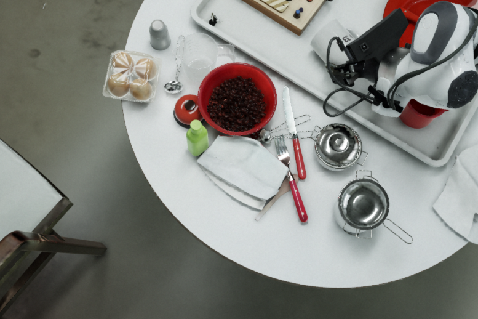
- the tea towel at x=255, y=184 width (real): 0.17 meters
- the red bowl at x=231, y=72 depth from viewpoint: 1.23 meters
- Distance (the clear measuring cup at x=205, y=50, the red bowl at x=231, y=72): 0.08 meters
